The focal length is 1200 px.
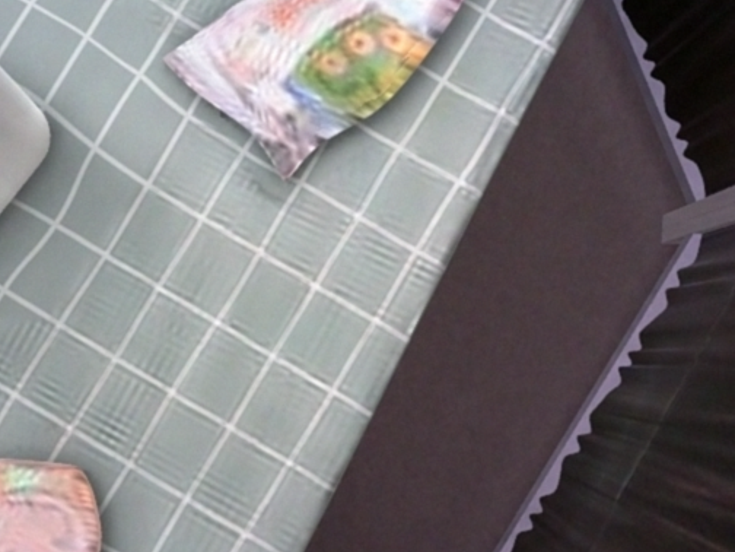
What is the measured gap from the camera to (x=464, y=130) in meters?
0.726

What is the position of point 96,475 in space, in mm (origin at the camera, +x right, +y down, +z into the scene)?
(-158, 117, 703)

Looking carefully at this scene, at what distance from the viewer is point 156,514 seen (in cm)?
70.3

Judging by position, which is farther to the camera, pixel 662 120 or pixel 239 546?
pixel 662 120

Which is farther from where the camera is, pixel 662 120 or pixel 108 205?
pixel 662 120

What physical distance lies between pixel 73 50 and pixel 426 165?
8.79 inches

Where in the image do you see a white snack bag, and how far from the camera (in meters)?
(312, 57), 0.682 meters

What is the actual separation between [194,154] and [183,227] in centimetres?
4.4

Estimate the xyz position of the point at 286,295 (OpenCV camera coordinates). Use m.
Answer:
(-0.048, 0.012, 0.715)

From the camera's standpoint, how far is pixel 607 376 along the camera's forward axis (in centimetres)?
131.0

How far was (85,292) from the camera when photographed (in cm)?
71.1

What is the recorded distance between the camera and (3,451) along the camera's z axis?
2.304 feet

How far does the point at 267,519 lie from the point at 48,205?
22.6cm

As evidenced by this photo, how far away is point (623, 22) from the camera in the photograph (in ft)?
4.390

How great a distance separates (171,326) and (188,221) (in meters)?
0.063

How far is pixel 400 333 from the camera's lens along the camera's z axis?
28.18 inches

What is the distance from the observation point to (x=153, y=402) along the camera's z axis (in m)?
0.708
